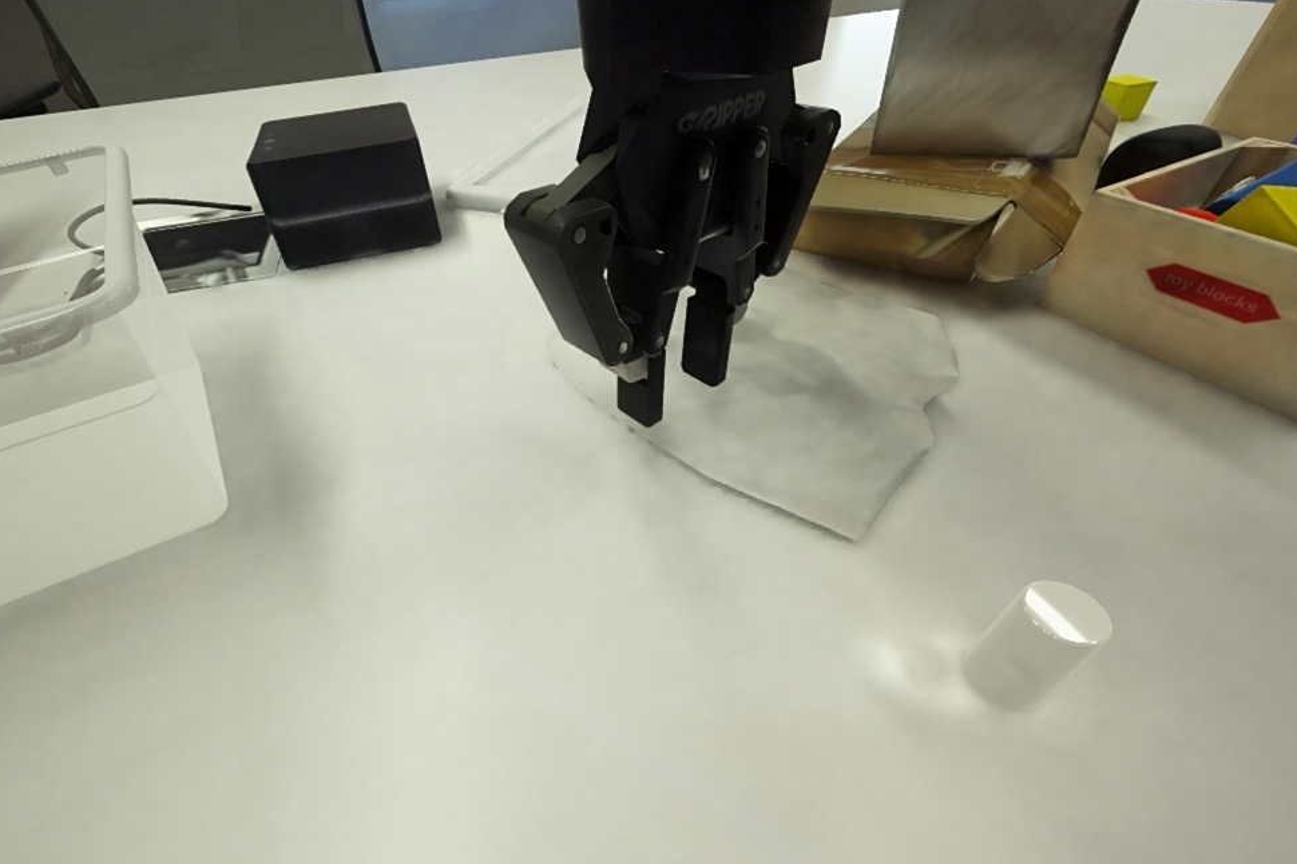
gripper opening for the black box at (346, 191) (cm):
11.7
the small translucent cylinder estimated length (cm):
4.4
est. distance the black box at (346, 191) to the small translucent cylinder at (1028, 650) (cm):
46.0
viewer distance to the black box at (346, 191) (cm):
42.1
